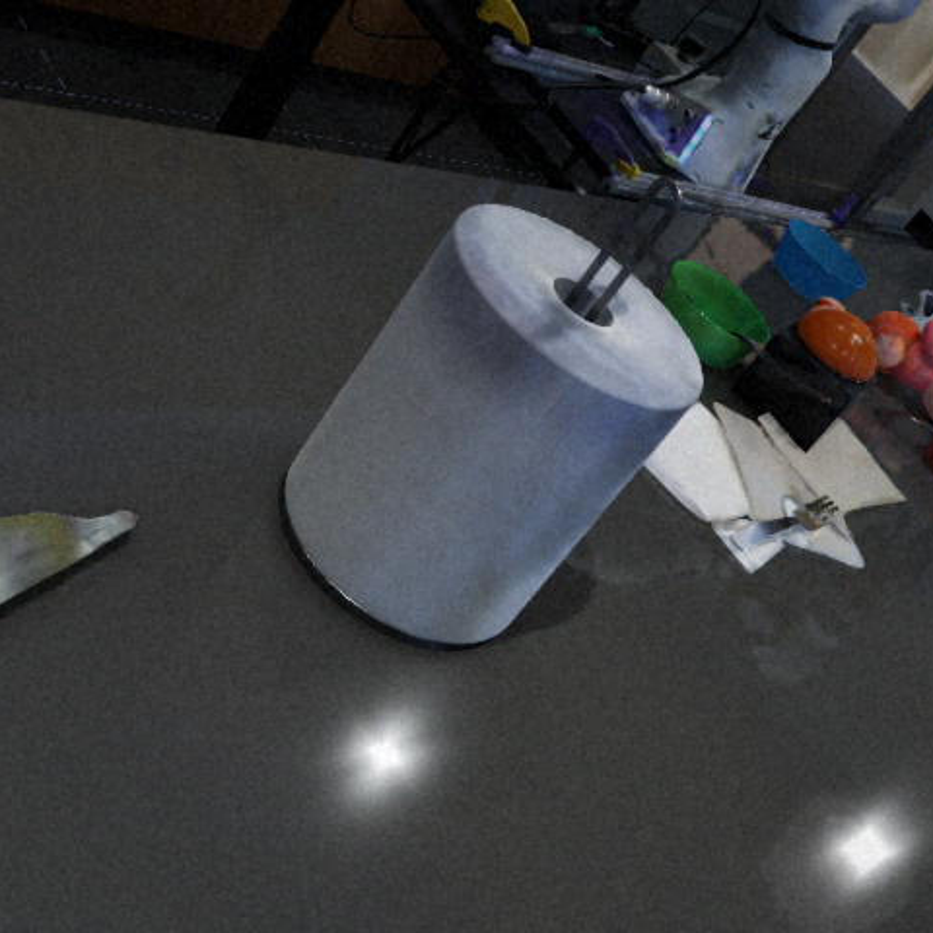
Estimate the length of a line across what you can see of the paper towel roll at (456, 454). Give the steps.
Physical size ≈ 25.9 cm
Edge pixels: (344, 593), (615, 261)
Apparent size = √((615 - 344)² + (593 - 261)²) = 429 px
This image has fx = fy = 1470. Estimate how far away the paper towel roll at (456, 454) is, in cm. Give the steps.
Depth = focal length × physical size / apparent size = 1470 × 25.9 / 429 = 88.7 cm
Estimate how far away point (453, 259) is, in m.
0.797
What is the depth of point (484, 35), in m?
1.941
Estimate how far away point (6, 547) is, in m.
0.725
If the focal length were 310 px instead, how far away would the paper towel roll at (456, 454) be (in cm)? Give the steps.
Depth = focal length × physical size / apparent size = 310 × 25.9 / 429 = 18.7 cm
